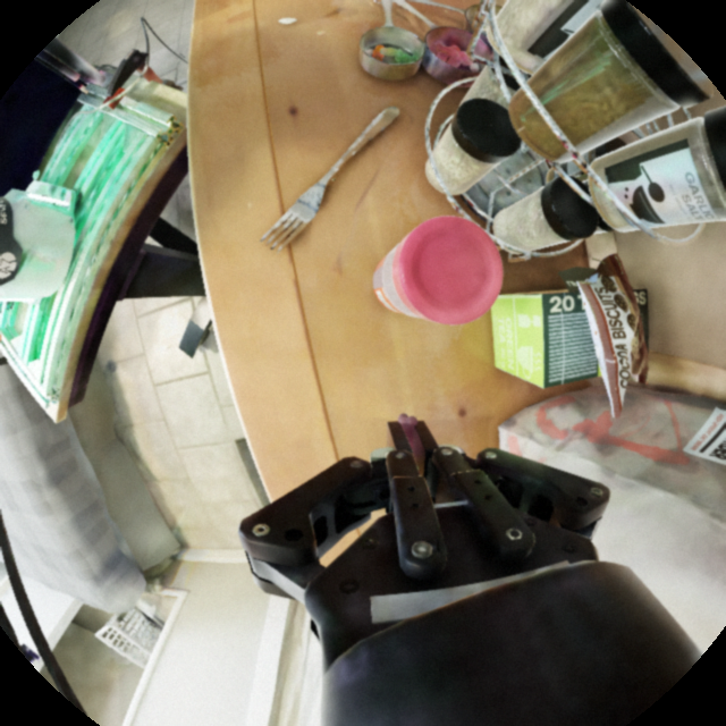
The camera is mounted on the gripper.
What's the depth of the snack bag at (614, 324) in this frame? (Unit: inches) Roughly is fine.
Answer: Around 6 in.
what is distance of the fork at (314, 194) to the camera
(Unit: inches) Roughly is fine.
Answer: Around 9 in.
Does point (559, 221) appear closer to the camera than point (152, 553) in this picture? True or false?
Answer: True.
Has point (251, 659) got more than 10 in of space between it and the camera? True or false?
Answer: True.
Distance of the snack bag at (614, 324) relative to point (235, 689)? (Unit: inches) Roughly is fine.
Answer: Around 54 in.
